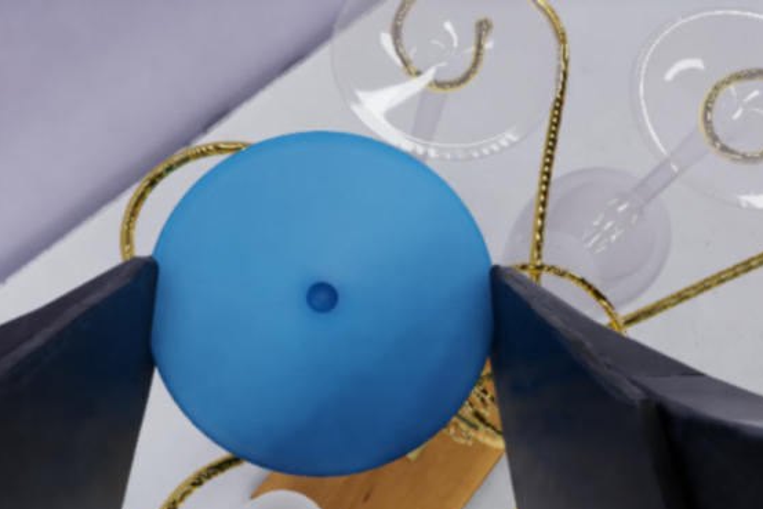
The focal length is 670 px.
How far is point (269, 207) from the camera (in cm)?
14.9
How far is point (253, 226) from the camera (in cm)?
14.8
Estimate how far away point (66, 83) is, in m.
0.416
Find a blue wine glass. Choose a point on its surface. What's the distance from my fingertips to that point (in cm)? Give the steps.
Where the fingertips would meet: pixel (322, 254), depth ≈ 14.3 cm
Blue wine glass: pixel (355, 306), depth ≈ 14.7 cm
Forward = object depth − fingertip depth = 14.7 − 14.3 = 0.4 cm
Right of the fingertips ≈ 0.7 cm
Down from the fingertips ≈ 1.1 cm
Straight-line distance = √(forward² + right² + down²) = √(0.4² + 0.7² + 1.1²) = 1.4 cm
